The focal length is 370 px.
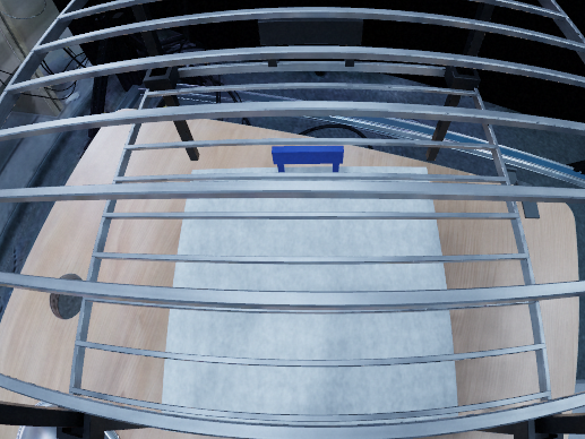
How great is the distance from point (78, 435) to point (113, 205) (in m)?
0.100

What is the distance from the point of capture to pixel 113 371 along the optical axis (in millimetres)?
295

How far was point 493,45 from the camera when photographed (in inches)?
38.86

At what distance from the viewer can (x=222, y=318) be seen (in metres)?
0.238

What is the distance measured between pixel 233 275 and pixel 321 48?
0.196 metres

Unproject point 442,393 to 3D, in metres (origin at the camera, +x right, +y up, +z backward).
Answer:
(0.095, -0.111, -0.204)

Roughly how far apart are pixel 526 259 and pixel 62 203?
45.3 cm

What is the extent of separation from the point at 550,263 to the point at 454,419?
1.196ft

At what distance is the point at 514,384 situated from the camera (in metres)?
0.265

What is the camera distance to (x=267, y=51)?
0.258 feet

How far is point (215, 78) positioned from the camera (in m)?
1.340

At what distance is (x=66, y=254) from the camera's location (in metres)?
0.354

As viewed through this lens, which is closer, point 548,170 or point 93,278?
point 93,278

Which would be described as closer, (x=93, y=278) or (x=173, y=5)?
(x=93, y=278)

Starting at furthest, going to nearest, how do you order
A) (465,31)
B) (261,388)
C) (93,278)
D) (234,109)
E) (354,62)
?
(465,31) → (261,388) → (354,62) → (93,278) → (234,109)

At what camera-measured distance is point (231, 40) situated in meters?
1.259

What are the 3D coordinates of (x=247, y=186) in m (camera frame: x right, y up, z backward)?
(-0.008, 0.006, -0.061)
